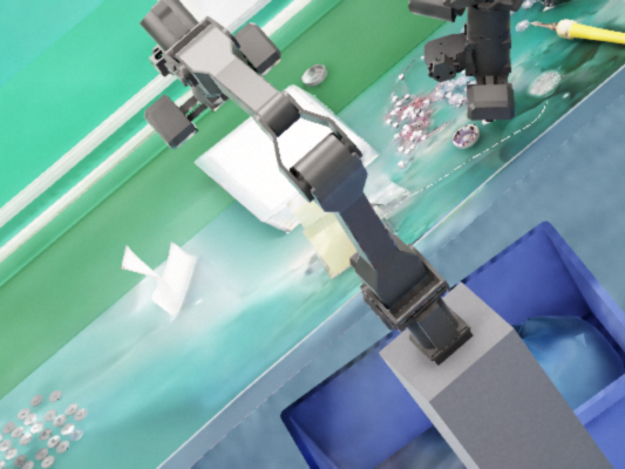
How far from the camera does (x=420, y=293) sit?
11.092 ft

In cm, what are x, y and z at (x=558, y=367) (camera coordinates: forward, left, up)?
(399.0, -35.9, -19.4)

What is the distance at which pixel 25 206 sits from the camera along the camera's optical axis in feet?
13.341

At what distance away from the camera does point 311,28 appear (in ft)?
13.402

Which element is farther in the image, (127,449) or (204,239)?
(204,239)

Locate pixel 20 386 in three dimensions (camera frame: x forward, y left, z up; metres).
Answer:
(3.848, 0.410, -0.213)

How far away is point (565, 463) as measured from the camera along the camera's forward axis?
3.522 m

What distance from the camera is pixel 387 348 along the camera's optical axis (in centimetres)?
349.4

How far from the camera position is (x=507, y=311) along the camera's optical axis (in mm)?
4155

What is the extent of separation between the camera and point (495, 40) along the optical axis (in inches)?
140.30

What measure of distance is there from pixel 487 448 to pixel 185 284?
22.16 inches

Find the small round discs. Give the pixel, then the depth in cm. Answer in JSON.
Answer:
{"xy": [60, 449], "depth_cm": 369.6}

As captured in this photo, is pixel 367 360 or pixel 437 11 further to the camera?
pixel 367 360

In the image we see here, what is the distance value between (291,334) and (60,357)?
404 mm

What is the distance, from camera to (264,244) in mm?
3778

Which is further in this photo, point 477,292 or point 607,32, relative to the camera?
point 477,292

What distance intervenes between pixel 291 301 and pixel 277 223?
14.6 centimetres

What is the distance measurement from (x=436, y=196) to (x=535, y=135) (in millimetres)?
154

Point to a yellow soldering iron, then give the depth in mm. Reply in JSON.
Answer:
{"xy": [582, 29], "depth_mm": 3702}
